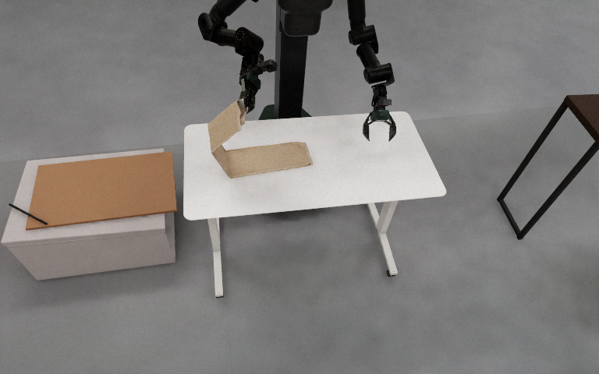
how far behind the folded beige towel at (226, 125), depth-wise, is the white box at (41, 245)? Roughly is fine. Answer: about 0.4 meters
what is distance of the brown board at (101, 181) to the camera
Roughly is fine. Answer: about 2.4 meters
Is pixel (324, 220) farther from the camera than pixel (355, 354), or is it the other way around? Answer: pixel (324, 220)
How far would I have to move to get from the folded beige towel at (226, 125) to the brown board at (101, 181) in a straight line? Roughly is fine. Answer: about 1.0 meters
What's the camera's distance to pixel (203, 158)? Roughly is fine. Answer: about 2.0 meters
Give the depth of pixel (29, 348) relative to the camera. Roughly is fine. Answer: about 2.2 meters
